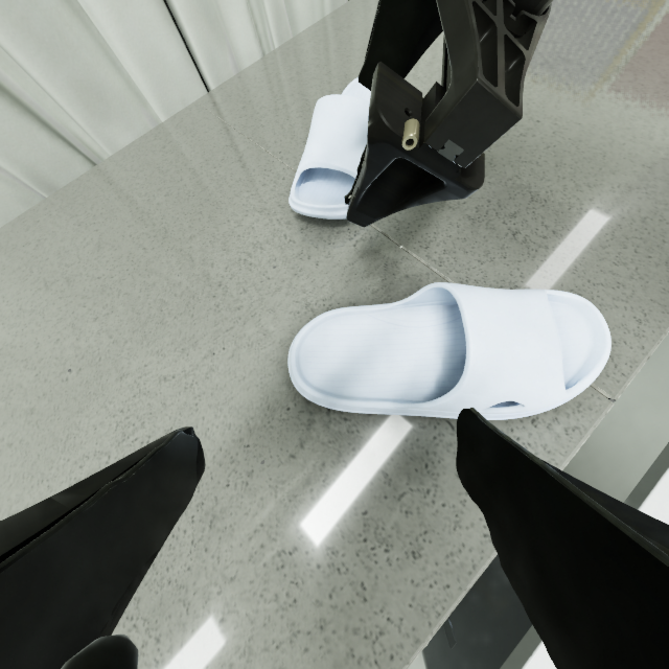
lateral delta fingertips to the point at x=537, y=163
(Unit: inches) right 8.7in
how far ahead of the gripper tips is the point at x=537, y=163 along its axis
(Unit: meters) 0.212m
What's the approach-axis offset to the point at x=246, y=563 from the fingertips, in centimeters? 4.4cm
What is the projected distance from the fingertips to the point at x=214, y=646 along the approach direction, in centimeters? 2.1cm
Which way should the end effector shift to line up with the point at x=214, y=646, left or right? left
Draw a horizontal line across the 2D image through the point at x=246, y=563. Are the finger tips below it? nope
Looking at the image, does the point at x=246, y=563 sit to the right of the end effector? nope
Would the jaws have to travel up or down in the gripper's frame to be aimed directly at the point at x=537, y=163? up
